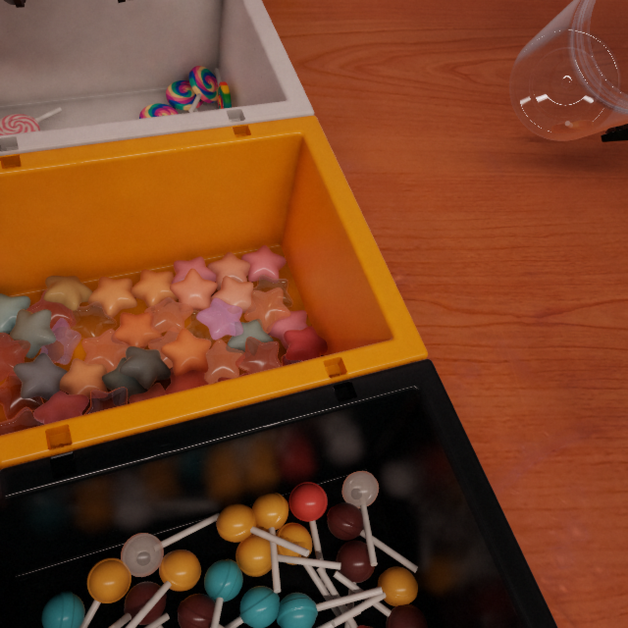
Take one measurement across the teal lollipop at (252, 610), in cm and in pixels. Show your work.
Real span ≈ 1.3 cm
Edge pixels: (240, 603), (272, 622)
Apparent span = sqrt((272 - 240)^2 + (622 - 603)^2) = 37 px
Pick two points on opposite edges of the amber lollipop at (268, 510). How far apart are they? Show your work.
Real span ≈ 1.4 cm
Edge pixels: (253, 503), (286, 519)
Apparent span = sqrt((286 - 253)^2 + (519 - 503)^2) = 37 px
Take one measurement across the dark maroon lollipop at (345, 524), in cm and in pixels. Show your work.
Real span ≈ 1.4 cm
Edge pixels: (343, 502), (347, 540)
Apparent span = sqrt((347 - 343)^2 + (540 - 502)^2) = 38 px
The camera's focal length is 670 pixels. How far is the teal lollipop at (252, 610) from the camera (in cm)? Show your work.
Distance = focal length * real span / apparent span = 670 * 1.3 / 37 = 23.5 cm
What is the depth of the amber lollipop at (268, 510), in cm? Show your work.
Distance = focal length * real span / apparent span = 670 * 1.4 / 37 = 25.4 cm
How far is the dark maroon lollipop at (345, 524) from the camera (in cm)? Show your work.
Distance = focal length * real span / apparent span = 670 * 1.4 / 38 = 24.7 cm
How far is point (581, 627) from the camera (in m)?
0.272
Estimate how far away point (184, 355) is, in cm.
28.6
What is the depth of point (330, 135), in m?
0.396
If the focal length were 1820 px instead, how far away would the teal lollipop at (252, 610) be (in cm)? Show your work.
Distance = focal length * real span / apparent span = 1820 * 1.3 / 37 = 63.9 cm
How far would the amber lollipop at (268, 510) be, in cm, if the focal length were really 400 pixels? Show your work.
Distance = focal length * real span / apparent span = 400 * 1.4 / 37 = 15.1 cm
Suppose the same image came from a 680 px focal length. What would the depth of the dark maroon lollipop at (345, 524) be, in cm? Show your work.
Distance = focal length * real span / apparent span = 680 * 1.4 / 38 = 25.1 cm
